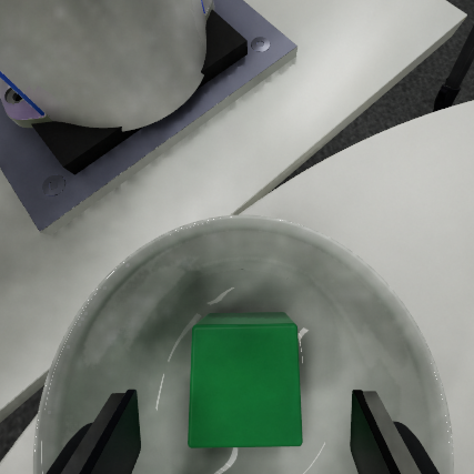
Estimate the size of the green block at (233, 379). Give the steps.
Physical size ≈ 4.9 cm
Endpoints: (189, 380), (299, 379)
Apparent size = √((299 − 189)² + (380 − 379)²) = 110 px
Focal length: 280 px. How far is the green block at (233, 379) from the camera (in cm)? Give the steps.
Distance = focal length × physical size / apparent size = 280 × 4.9 / 110 = 12.5 cm
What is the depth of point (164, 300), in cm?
16.4
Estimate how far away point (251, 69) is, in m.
0.24
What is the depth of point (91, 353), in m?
0.12
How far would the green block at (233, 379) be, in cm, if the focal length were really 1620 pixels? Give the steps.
Distance = focal length × physical size / apparent size = 1620 × 4.9 / 110 = 72.2 cm
